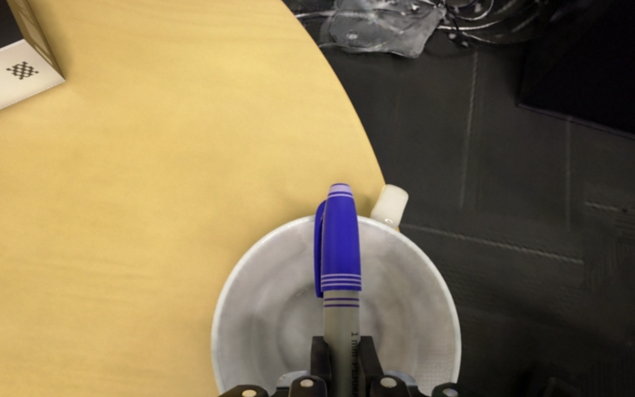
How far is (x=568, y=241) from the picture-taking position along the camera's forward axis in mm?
1049

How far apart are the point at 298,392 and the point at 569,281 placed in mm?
1107

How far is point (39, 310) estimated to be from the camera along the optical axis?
10.90 inches

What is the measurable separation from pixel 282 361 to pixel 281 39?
0.263 m

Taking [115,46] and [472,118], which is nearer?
[115,46]

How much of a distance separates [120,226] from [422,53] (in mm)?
1149

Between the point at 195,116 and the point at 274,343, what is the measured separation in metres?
0.188

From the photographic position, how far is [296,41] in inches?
13.92

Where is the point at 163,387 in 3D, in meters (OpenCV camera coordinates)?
(-0.100, 0.123, 0.262)

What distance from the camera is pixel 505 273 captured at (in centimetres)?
101.8

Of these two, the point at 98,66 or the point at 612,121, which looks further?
the point at 612,121

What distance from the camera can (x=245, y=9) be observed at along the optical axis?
1.194 feet

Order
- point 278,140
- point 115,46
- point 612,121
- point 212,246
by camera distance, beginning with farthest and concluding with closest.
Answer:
point 612,121 > point 115,46 > point 278,140 > point 212,246

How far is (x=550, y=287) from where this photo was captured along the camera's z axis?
39.70 inches

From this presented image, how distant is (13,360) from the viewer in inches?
10.48

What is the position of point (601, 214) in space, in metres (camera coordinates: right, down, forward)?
(0.765, 0.043, 1.076)

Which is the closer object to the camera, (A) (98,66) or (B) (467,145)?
(A) (98,66)

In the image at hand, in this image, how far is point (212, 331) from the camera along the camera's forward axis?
190 mm

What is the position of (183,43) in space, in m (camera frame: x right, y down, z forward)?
(-0.117, -0.134, 0.351)

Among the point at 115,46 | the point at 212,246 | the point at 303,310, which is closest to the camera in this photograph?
the point at 303,310

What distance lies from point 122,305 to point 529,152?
1145 millimetres

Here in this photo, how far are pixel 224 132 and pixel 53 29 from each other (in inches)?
7.26

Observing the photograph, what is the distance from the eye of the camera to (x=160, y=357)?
0.880ft
